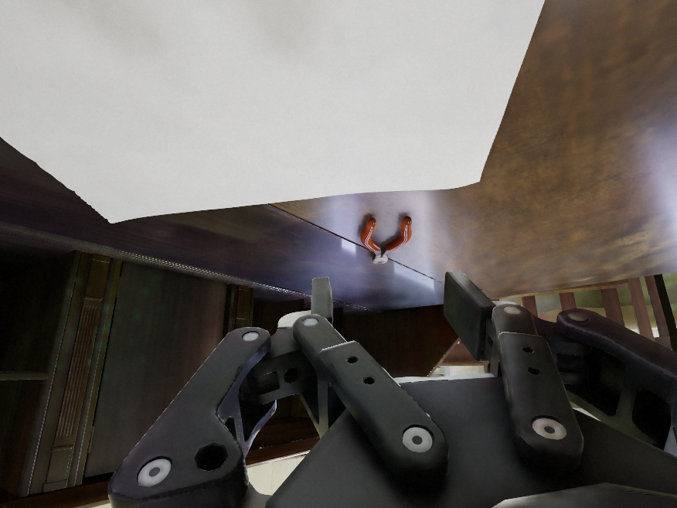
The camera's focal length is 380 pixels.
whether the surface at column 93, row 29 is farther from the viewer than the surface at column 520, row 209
Nope.

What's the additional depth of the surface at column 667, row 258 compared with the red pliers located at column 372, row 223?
17.1 centimeters.

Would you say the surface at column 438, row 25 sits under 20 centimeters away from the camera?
Yep.

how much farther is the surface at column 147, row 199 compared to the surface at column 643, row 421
18.5 centimeters.

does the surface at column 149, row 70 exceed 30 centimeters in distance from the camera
Nope.

